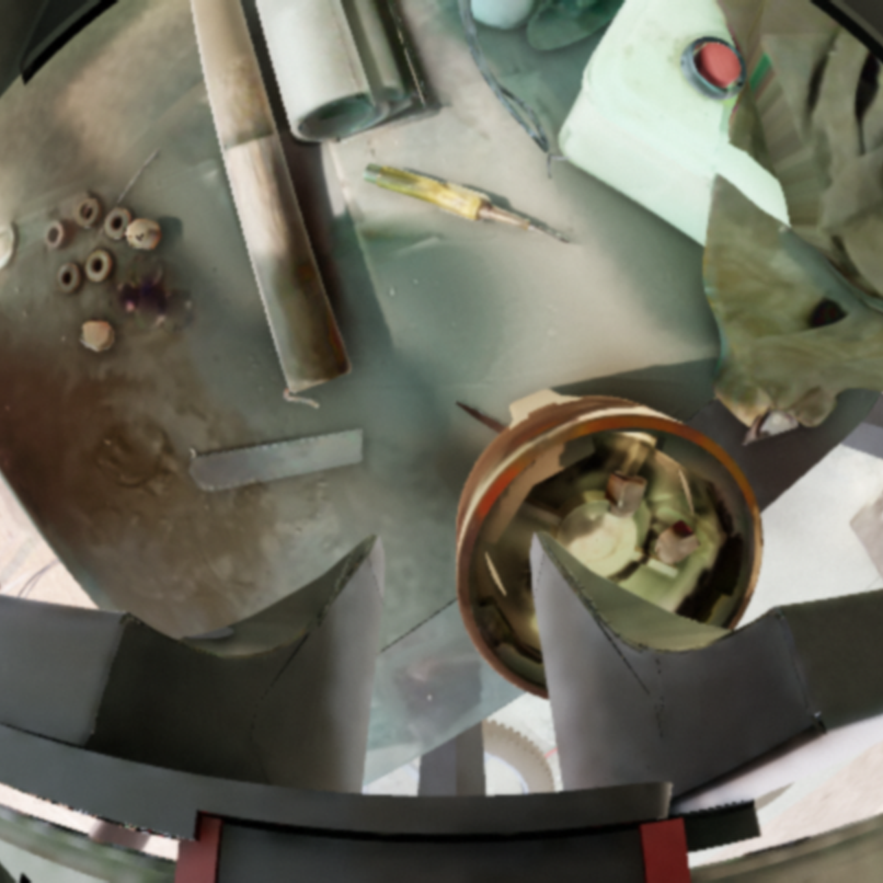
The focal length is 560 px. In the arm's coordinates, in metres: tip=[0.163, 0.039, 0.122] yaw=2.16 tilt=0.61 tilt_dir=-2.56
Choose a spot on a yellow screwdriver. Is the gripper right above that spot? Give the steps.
Yellow screwdriver: pixel (398, 181)
Going straight down, the gripper lands at: (457, 417)
Error right in the image ≈ -0.031 m
Error up in the image ≈ 0.135 m
Image right, in the arm's axes = (cos(yaw), sin(yaw)) = (cos(2.16), sin(2.16)) = (-0.556, 0.831)
Image up, in the arm's axes = (-sin(yaw), cos(yaw)) = (-0.831, -0.556)
Move = error right * image right + error up * image up = -0.031 * (-0.556, 0.831) + 0.135 * (-0.831, -0.556) = (-0.095, -0.101) m
Goal = tip + move = (0.163, 0.039) + (-0.095, -0.101) = (0.068, -0.062) m
Length of the move = sqrt((-0.095)^2 + (-0.101)^2) = 0.139 m
Lined up (within 0.02 m)? 0.139 >= 0.02, so no
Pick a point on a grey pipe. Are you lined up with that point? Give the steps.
Grey pipe: pixel (293, 39)
Going straight down, the gripper lands at: (457, 417)
Error right in the image ≈ -0.085 m
Error up in the image ≈ 0.212 m
Image right, in the arm's axes = (cos(yaw), sin(yaw)) = (cos(2.16), sin(2.16)) = (-0.556, 0.831)
Image up, in the arm's axes = (-sin(yaw), cos(yaw)) = (-0.831, -0.556)
Move = error right * image right + error up * image up = -0.085 * (-0.556, 0.831) + 0.212 * (-0.831, -0.556) = (-0.129, -0.189) m
Goal = tip + move = (0.163, 0.039) + (-0.129, -0.189) = (0.034, -0.150) m
Length of the move = sqrt((-0.129)^2 + (-0.189)^2) = 0.229 m
Lined up (within 0.02 m)? 0.229 >= 0.02, so no
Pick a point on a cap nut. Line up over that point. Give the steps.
Cap nut: pixel (631, 492)
Going straight down, the gripper lands at: (457, 417)
Error right in the image ≈ 0.080 m
Error up in the image ≈ -0.024 m
Image right, in the arm's axes = (cos(yaw), sin(yaw)) = (cos(2.16), sin(2.16)) = (-0.556, 0.831)
Image up, in the arm's axes = (-sin(yaw), cos(yaw)) = (-0.831, -0.556)
Move = error right * image right + error up * image up = 0.080 * (-0.556, 0.831) + (-0.024) * (-0.831, -0.556) = (-0.025, 0.080) m
Goal = tip + move = (0.163, 0.039) + (-0.025, 0.080) = (0.138, 0.119) m
Length of the move = sqrt((-0.025)^2 + 0.080^2) = 0.084 m
Lined up to begin with (within 0.02 m)? 0.084 >= 0.02, so no
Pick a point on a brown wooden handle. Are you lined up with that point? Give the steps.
Brown wooden handle: pixel (271, 192)
Going straight down, the gripper lands at: (457, 417)
Error right in the image ≈ -0.097 m
Error up in the image ≈ 0.129 m
Image right, in the arm's axes = (cos(yaw), sin(yaw)) = (cos(2.16), sin(2.16)) = (-0.556, 0.831)
Image up, in the arm's axes = (-sin(yaw), cos(yaw)) = (-0.831, -0.556)
Move = error right * image right + error up * image up = -0.097 * (-0.556, 0.831) + 0.129 * (-0.831, -0.556) = (-0.053, -0.152) m
Goal = tip + move = (0.163, 0.039) + (-0.053, -0.152) = (0.110, -0.113) m
Length of the move = sqrt((-0.053)^2 + (-0.152)^2) = 0.161 m
Lined up (within 0.02 m)? 0.161 >= 0.02, so no
